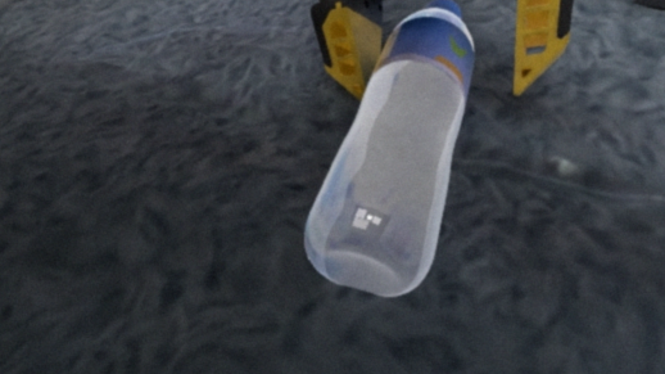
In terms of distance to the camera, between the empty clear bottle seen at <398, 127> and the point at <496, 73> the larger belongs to the point at <496, 73>.
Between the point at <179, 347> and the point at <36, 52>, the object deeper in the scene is the point at <36, 52>.
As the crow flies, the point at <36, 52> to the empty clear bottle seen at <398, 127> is 36.0 centimeters.
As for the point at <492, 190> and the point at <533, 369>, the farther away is the point at <492, 190>.
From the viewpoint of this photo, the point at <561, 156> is 21.0 centimeters away.
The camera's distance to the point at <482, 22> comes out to 29.8 centimeters.
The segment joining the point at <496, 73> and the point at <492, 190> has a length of 10.5 centimeters.
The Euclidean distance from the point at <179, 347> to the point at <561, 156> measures 21.9 centimeters.
